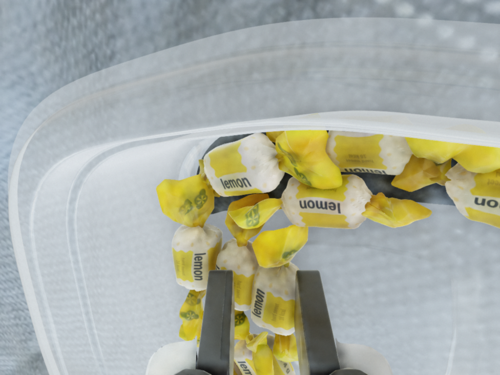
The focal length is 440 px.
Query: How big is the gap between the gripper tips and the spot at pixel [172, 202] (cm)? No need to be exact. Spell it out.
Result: Four centimetres.
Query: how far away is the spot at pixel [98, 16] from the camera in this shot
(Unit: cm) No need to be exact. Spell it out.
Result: Thirteen centimetres.
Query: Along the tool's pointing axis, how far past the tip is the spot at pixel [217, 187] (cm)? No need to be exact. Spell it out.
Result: One centimetre.
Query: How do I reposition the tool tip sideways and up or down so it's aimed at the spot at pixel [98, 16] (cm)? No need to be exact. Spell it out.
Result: Five centimetres to the left / eight centimetres up.
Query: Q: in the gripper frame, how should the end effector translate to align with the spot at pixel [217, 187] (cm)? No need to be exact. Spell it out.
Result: One centimetre to the left / three centimetres up.
